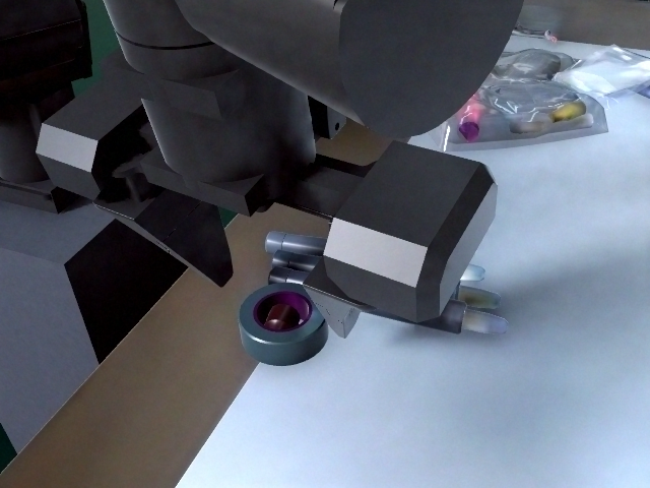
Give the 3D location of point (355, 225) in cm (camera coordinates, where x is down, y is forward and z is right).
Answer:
(-0.6, 20.8, 1.0)

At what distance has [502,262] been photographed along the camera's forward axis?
36.8cm

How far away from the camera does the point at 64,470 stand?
0.910ft

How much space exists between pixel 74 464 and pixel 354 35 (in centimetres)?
23.9

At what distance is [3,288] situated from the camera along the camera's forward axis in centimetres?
42.2

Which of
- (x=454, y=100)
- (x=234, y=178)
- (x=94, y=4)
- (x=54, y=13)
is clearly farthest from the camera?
(x=94, y=4)

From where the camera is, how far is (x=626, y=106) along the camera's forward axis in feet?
1.697

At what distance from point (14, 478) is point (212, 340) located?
0.353ft

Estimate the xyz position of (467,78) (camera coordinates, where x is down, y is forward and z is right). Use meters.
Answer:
(-0.037, 0.146, 0.032)

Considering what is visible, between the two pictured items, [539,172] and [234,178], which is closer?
[234,178]

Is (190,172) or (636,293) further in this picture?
(636,293)

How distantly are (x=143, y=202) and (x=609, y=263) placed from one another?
25.5 centimetres

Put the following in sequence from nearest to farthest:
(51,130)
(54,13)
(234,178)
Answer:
(234,178) < (51,130) < (54,13)

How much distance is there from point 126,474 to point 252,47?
8.12 inches

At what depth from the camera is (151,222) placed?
279mm

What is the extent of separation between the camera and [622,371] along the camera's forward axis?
303 millimetres

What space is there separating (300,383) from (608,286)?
17.7 cm

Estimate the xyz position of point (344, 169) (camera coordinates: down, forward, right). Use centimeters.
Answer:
(-2.8, 24.7, 0.8)

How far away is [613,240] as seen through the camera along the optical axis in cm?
38.1

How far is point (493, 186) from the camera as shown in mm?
223

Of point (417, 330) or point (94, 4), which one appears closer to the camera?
point (417, 330)

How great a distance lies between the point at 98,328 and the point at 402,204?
0.283 meters

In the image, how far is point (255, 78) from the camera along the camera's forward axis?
0.658 ft
